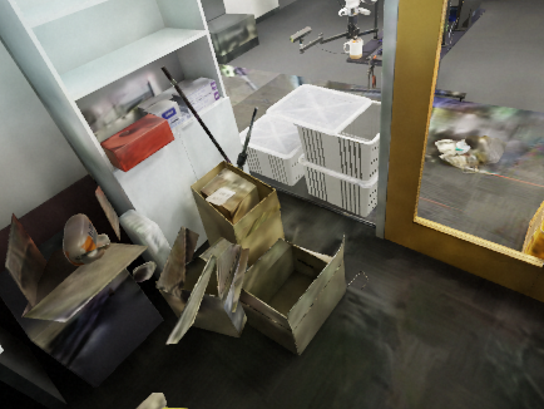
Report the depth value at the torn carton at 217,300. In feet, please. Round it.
about 5 ft
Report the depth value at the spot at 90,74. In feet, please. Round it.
about 5 ft
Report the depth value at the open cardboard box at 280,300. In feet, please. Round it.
about 7 ft
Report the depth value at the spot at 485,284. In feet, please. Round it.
about 6 ft
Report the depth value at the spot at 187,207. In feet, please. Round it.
about 7 ft
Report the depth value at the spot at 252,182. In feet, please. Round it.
about 6 ft
